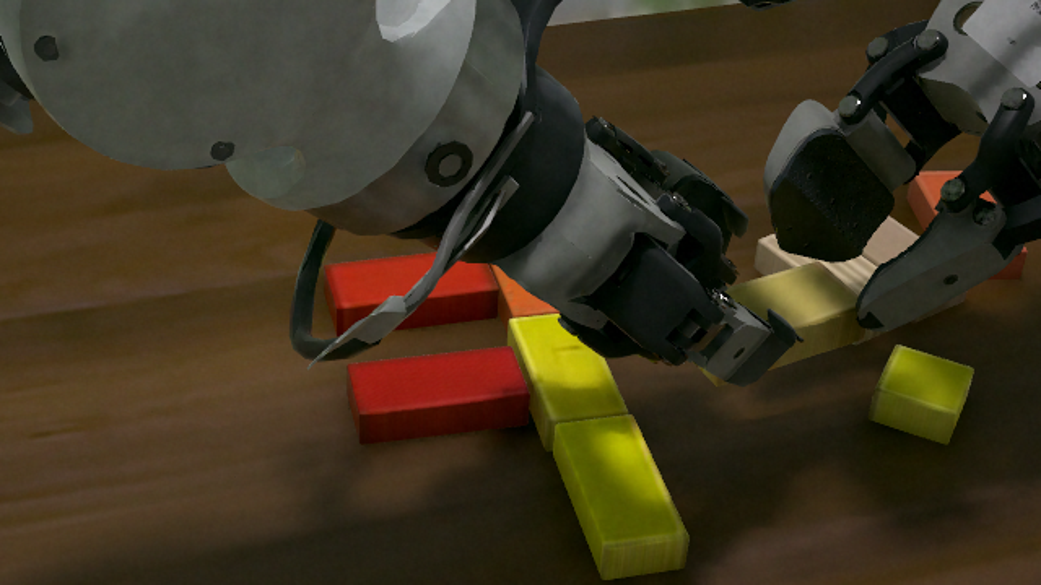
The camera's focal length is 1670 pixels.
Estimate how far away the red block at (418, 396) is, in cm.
58.5
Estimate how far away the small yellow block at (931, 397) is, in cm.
58.8
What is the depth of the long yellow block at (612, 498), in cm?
55.7
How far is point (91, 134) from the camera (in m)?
0.336
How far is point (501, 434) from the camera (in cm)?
58.8
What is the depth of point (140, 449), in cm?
57.1
